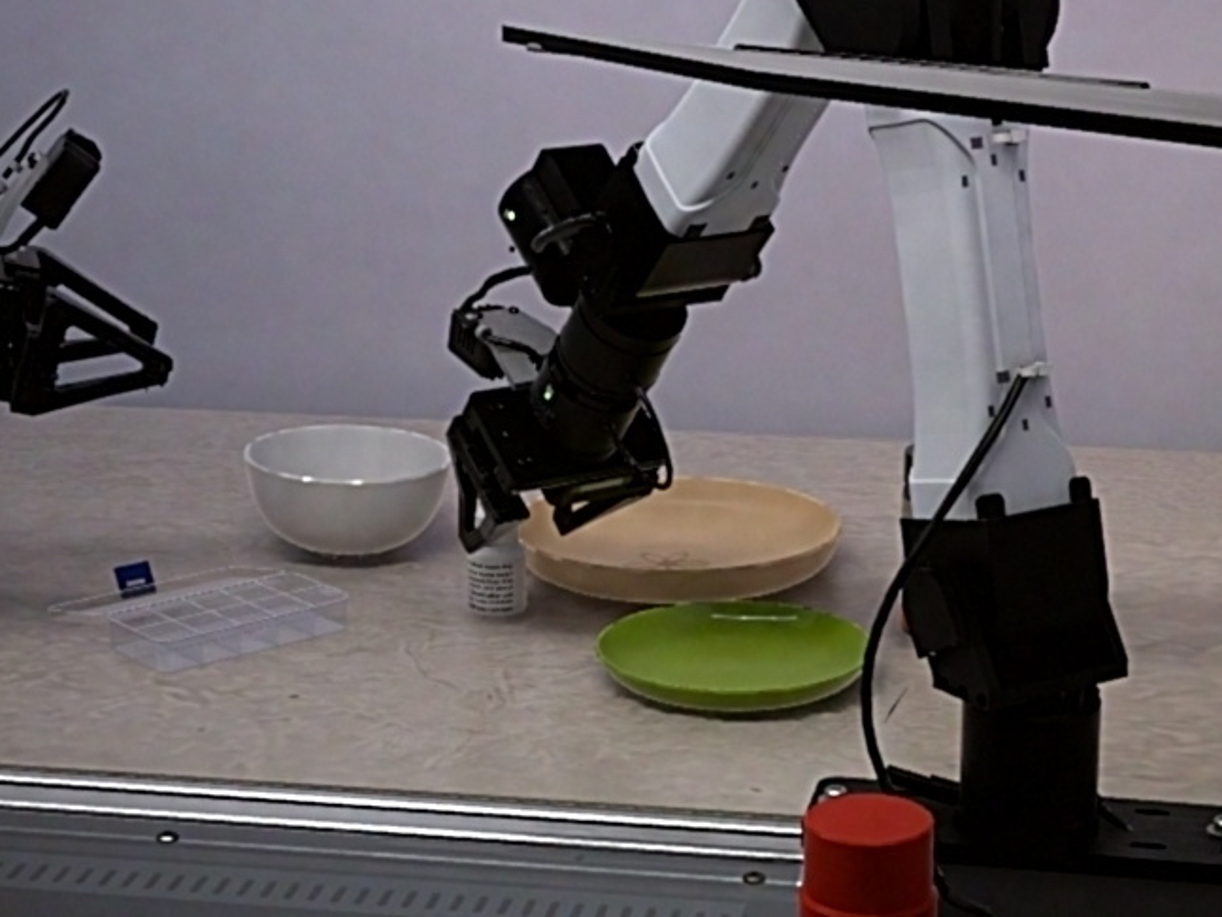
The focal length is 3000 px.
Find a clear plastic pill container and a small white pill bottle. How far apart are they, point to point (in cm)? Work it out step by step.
Clear plastic pill container: pixel (225, 631), depth ≈ 165.0 cm
Small white pill bottle: pixel (495, 595), depth ≈ 172.4 cm
Difference across the image ≈ 14.5 cm
Depth difference = 172.4 − 165.0 = 7.4 cm
Total distance = √(difference across the image² + depth difference²) = √(14.5² + 7.4²) = 16.3 cm
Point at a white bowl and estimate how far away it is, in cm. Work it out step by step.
Location: (395, 483)
Edges: (250, 491), (445, 491)
Apparent span = 445 − 250 = 195 px
Physical span ≈ 11.8 cm
Depth = focal length × physical span / apparent span = 3000 × 11.8 / 195 = 181.5 cm
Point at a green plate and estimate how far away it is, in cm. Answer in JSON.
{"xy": [738, 674], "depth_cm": 162.5}
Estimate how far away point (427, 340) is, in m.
2.23
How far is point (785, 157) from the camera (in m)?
1.47
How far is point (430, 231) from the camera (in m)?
2.21
